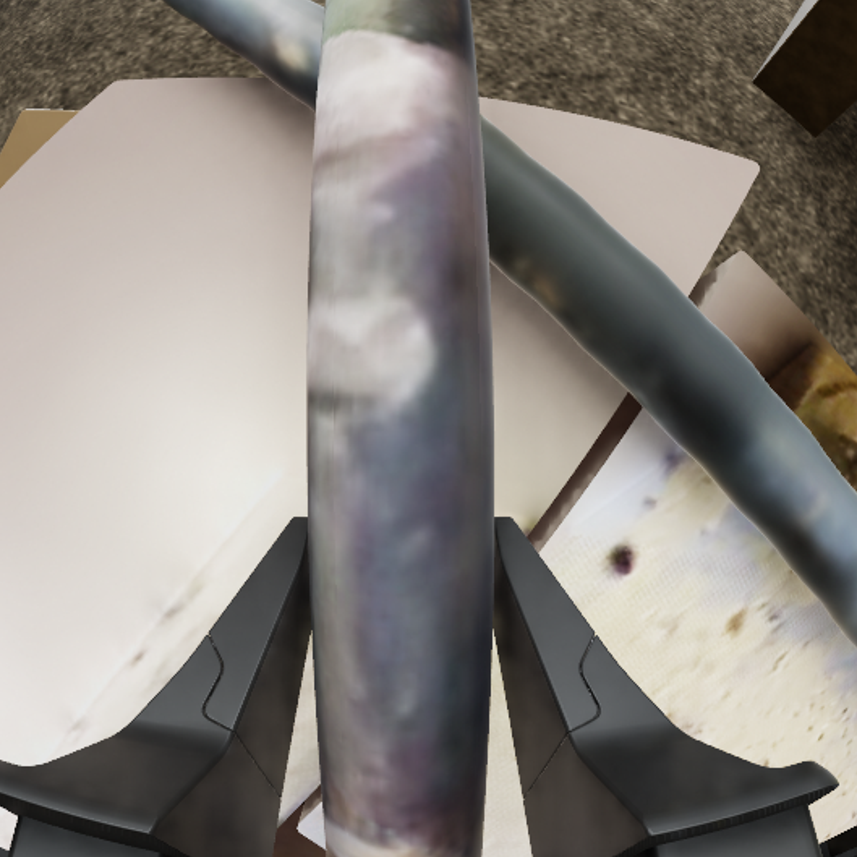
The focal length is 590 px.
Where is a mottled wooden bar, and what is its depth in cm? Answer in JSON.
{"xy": [422, 538], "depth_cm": 9.3}
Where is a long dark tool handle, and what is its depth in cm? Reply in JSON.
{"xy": [647, 352], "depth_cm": 17.9}
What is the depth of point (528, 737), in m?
0.09
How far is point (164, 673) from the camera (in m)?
0.20
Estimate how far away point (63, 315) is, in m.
0.22
